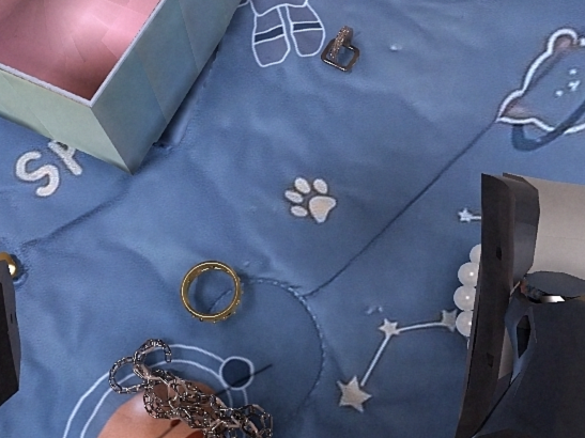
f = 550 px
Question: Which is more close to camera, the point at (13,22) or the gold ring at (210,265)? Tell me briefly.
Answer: That would be the gold ring at (210,265).

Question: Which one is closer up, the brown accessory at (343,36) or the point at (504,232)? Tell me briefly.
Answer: That would be the point at (504,232).

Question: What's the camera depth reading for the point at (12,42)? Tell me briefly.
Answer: Its depth is about 10.4 inches.

